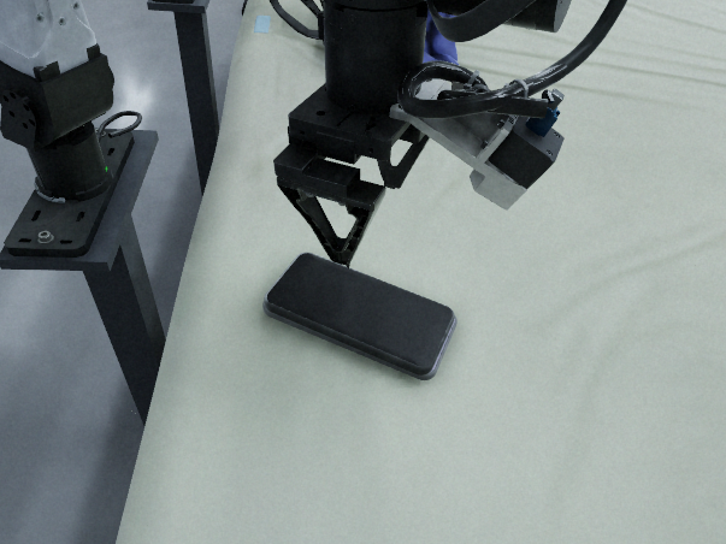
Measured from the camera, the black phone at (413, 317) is 46.5 cm away.
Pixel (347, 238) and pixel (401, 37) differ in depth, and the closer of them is pixel (401, 37).
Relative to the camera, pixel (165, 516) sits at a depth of 35.3 cm.
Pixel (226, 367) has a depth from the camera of 43.6 cm.
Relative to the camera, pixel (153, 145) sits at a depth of 63.3 cm.
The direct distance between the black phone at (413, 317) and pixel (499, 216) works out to 20.4 cm.
